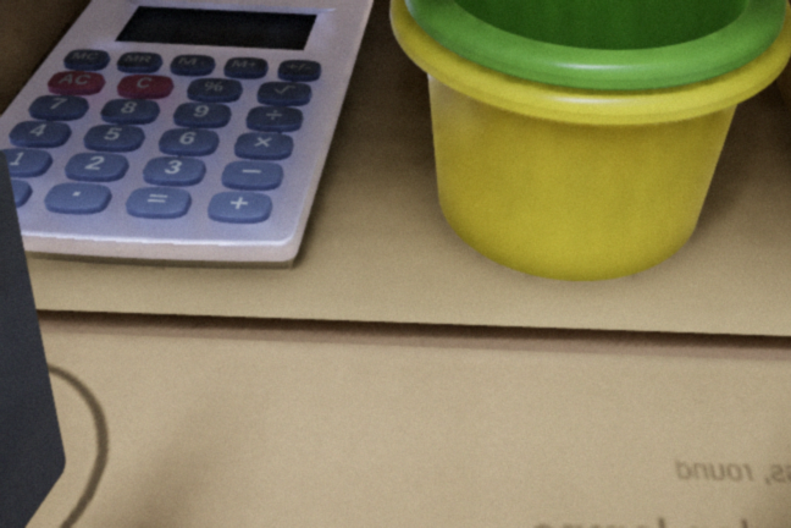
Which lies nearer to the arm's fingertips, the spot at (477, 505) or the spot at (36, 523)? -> The spot at (477, 505).
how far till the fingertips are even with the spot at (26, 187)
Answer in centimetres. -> 6.7 centimetres.
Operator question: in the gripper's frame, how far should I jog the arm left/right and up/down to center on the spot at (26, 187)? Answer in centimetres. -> 6.7 centimetres to the left, 1.4 centimetres down.
